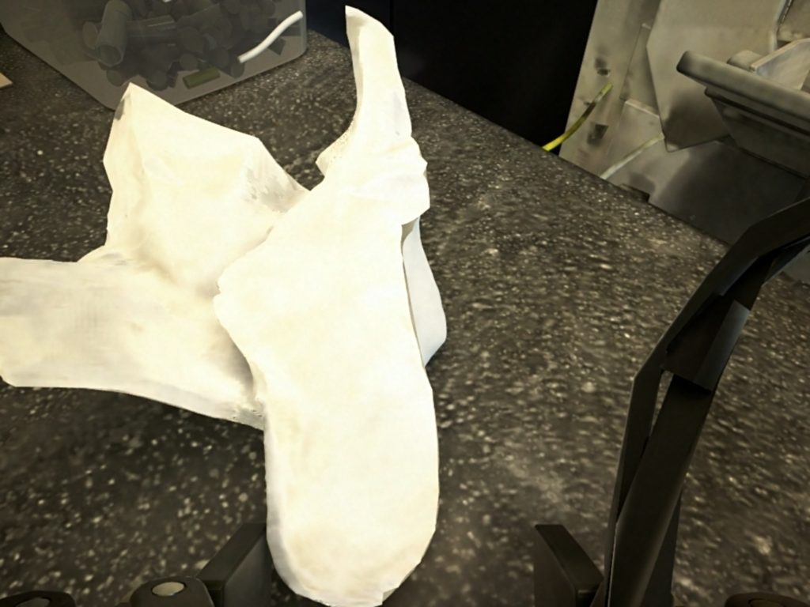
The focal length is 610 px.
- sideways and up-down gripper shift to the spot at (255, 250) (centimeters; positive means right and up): [-4.1, 7.8]
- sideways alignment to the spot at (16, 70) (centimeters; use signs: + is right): -25.5
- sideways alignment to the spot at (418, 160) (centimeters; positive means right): 0.5
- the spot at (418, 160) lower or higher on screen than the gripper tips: higher
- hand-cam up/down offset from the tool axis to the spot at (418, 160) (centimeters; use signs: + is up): 11.0
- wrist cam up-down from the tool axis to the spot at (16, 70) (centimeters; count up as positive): 22.7
